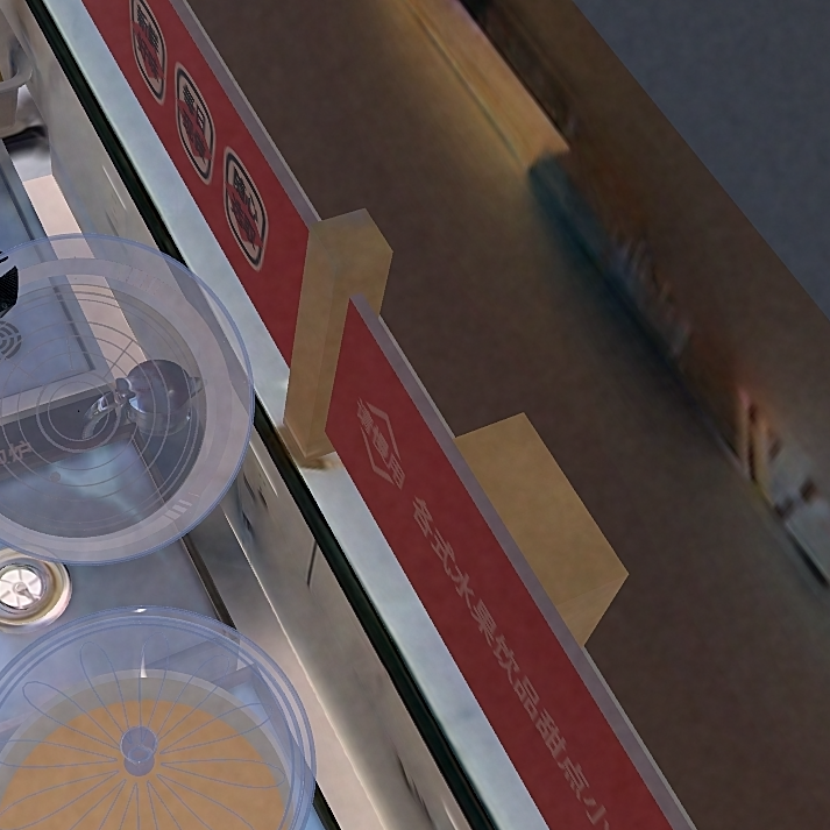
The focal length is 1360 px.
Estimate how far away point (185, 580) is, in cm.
156.3
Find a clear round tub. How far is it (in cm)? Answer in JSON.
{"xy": [101, 498], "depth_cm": 152.6}
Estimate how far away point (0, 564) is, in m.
1.541
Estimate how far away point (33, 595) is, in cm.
152.4
